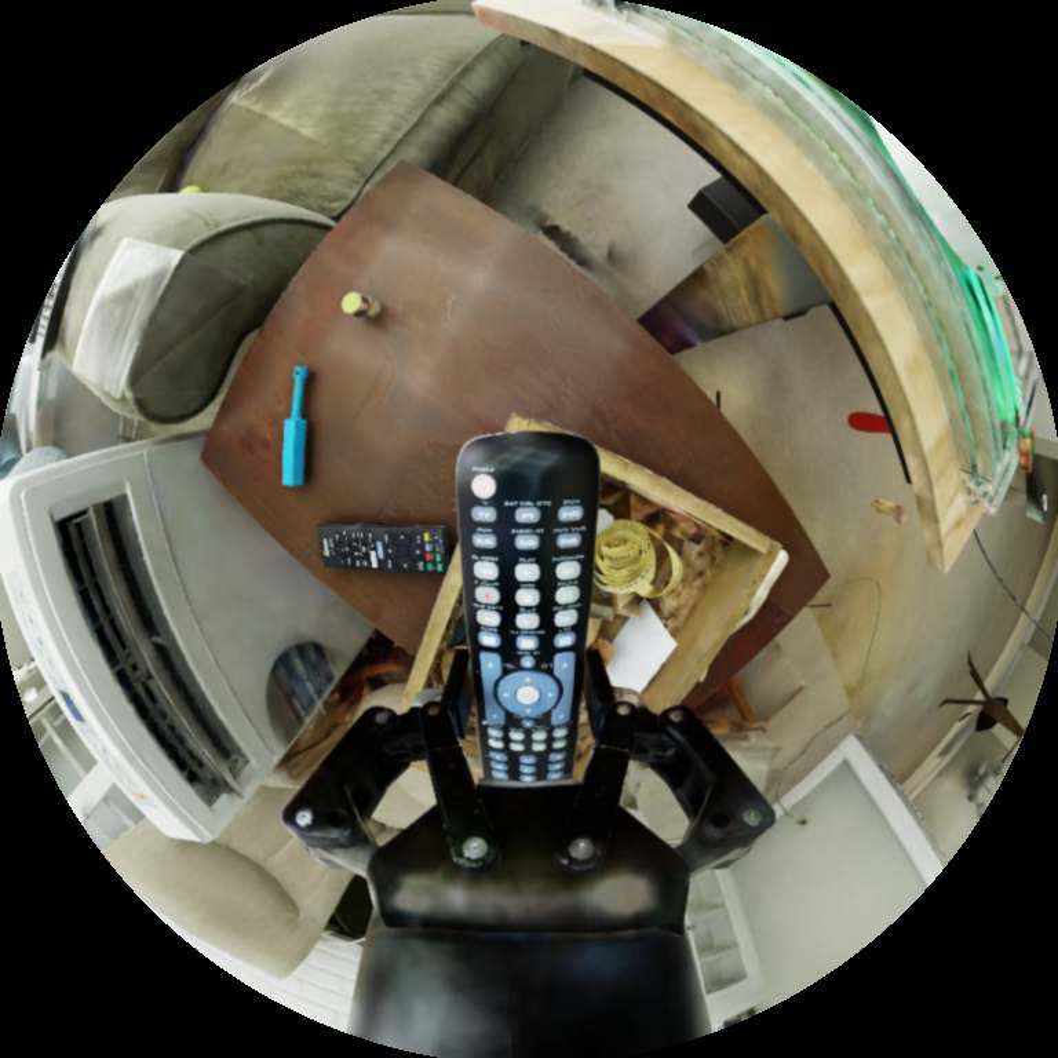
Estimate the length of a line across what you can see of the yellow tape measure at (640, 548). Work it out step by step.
Physical size ≈ 5.5 cm
Opposite edges: (634, 590), (644, 524)
Size in pixels = √((644 - 634)² + (590 - 524)²) = 67 px
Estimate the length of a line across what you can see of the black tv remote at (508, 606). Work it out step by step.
Physical size ≈ 4.7 cm
Opposite edges: (464, 606), (590, 606)
Size in pixels = 590 - 464 = 126 px
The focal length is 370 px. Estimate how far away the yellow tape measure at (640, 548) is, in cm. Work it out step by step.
Depth = focal length · physical size / size in pixels = 370 · 5.5 / 67 = 30.4 cm
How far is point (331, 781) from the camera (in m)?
0.08
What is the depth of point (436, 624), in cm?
22.3
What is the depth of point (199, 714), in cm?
29.7
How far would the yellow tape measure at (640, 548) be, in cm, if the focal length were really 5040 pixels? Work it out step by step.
Depth = focal length · physical size / size in pixels = 5040 · 5.5 / 67 = 413.7 cm
